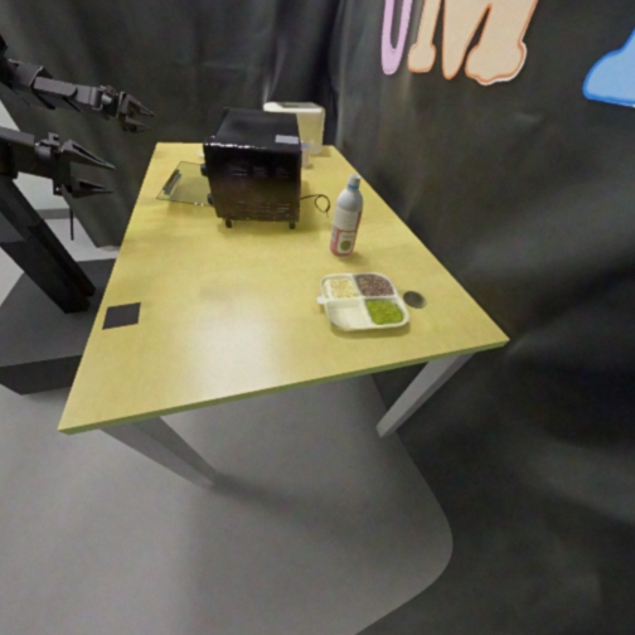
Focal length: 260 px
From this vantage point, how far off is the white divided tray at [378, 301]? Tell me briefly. 56.9 centimetres.
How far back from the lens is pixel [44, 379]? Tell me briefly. It's 102.5 centimetres away.
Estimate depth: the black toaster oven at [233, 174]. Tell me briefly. Estimated at 61.9 centimetres.
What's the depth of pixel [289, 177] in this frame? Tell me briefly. Close to 63.6 centimetres.
